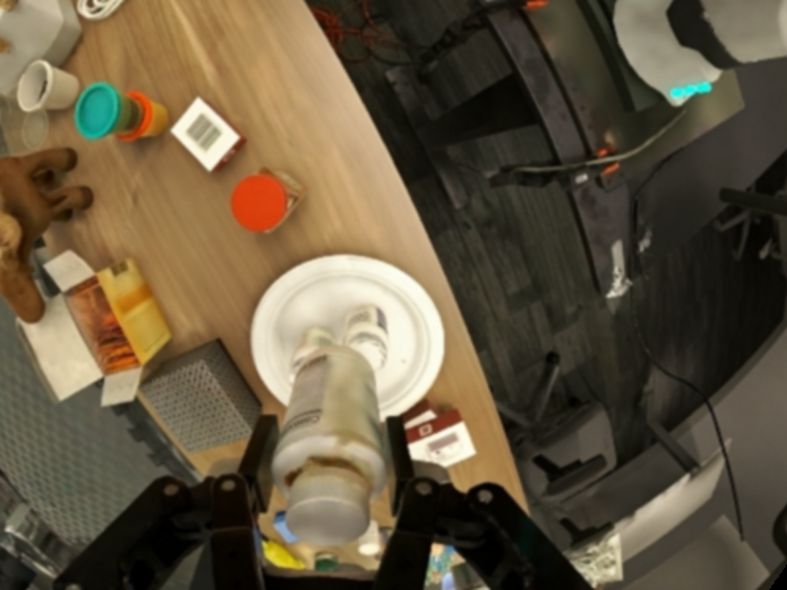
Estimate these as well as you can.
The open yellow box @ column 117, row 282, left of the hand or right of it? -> left
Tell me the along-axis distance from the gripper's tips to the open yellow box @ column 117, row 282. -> 8 inches
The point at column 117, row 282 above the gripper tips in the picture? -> yes
